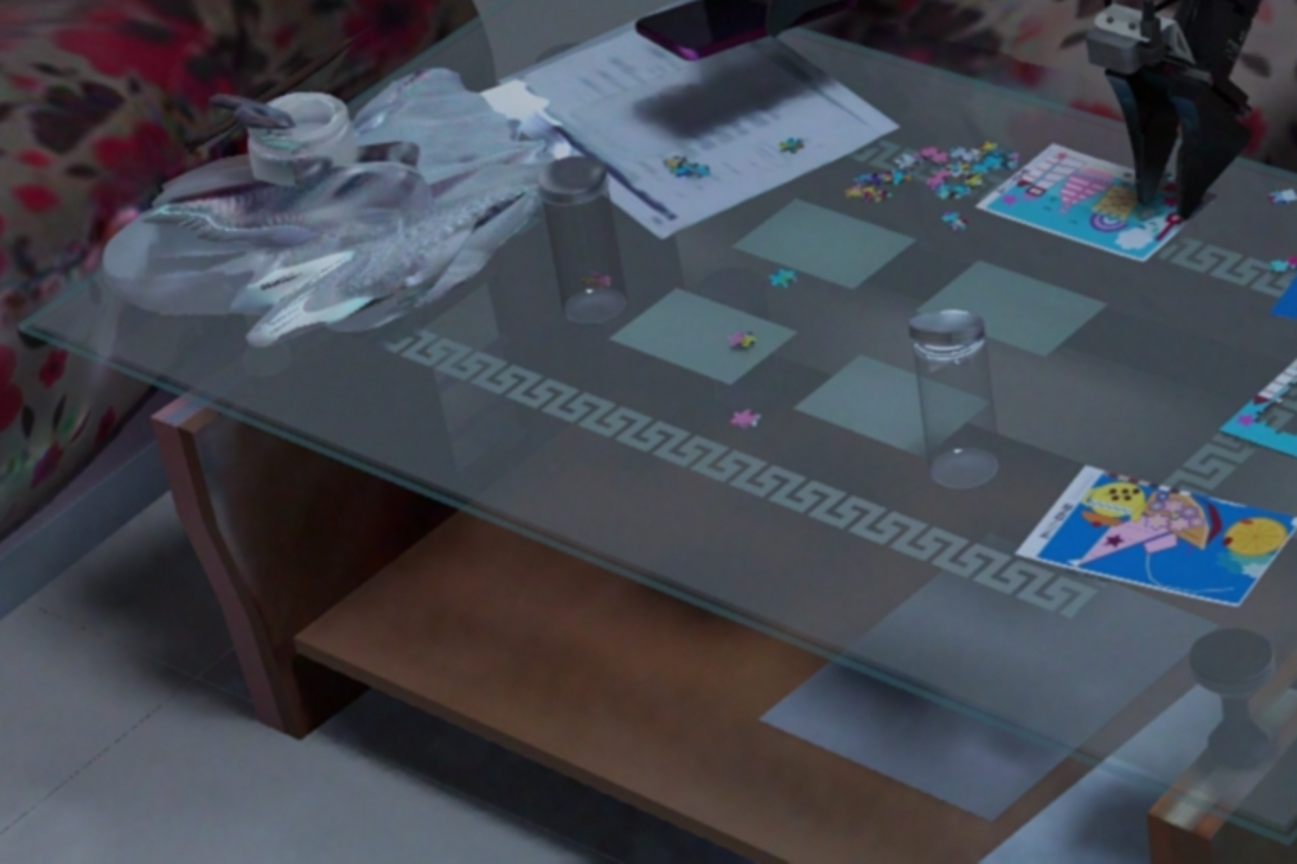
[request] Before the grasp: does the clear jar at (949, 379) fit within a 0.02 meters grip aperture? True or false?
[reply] false
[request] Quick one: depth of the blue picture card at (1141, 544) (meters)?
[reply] 2.76 meters
